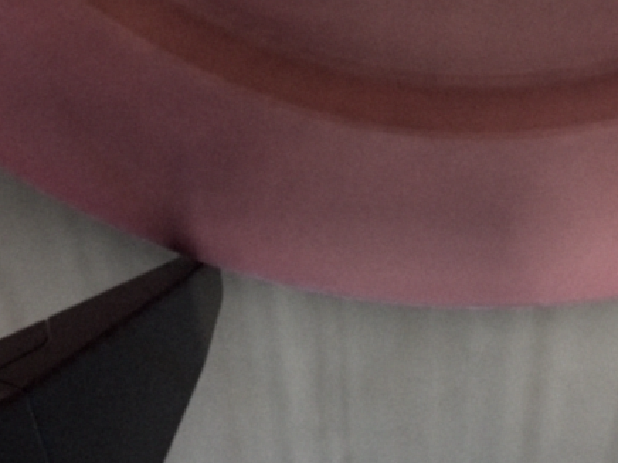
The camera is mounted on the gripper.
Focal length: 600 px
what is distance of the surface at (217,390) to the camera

138 millimeters

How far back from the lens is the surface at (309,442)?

142 millimeters

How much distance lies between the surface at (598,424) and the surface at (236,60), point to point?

108 millimeters

